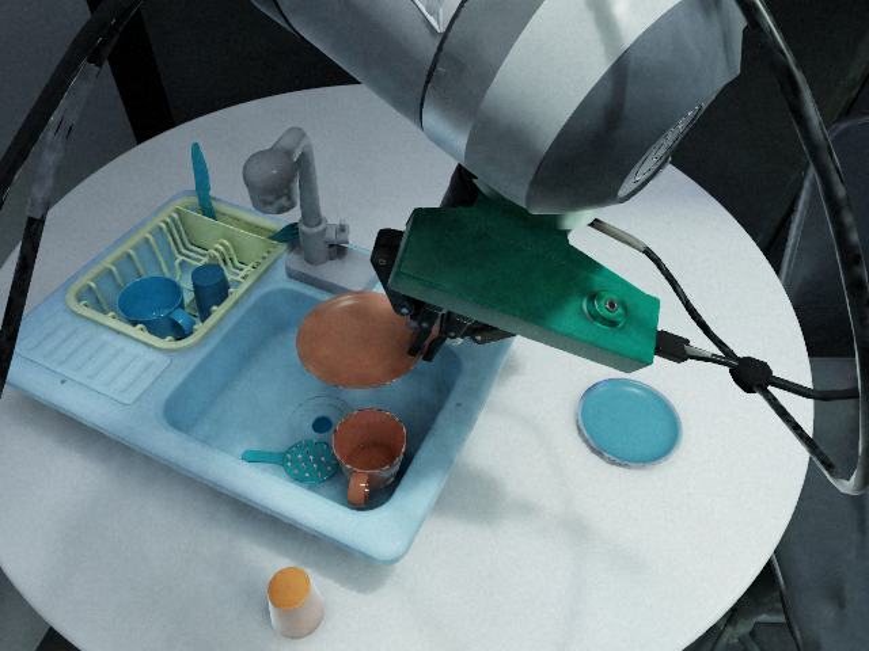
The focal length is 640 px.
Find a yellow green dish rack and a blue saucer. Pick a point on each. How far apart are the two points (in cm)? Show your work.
Yellow green dish rack: pixel (242, 229), depth ≈ 65.7 cm
Blue saucer: pixel (619, 433), depth ≈ 61.0 cm
Offset across the image ≈ 42.6 cm
Depth offset = 65.7 - 61.0 = 4.7 cm
Straight-line distance = √(offset across the image² + depth offset²) = √(42.6² + 4.7²) = 42.9 cm
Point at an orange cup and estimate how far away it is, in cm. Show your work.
Position in the image: (361, 446)
Edge pixels: (360, 409), (382, 487)
Span in pixels = √((382 - 360)² + (487 - 409)²) = 81 px
Actual span ≈ 6.5 cm
Depth = focal length × actual span / span in pixels = 640 × 6.5 / 81 = 51.4 cm
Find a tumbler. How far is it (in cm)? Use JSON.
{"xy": [296, 604], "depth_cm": 44.8}
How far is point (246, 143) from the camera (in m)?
0.914
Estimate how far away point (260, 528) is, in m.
0.539
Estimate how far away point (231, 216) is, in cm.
65.1
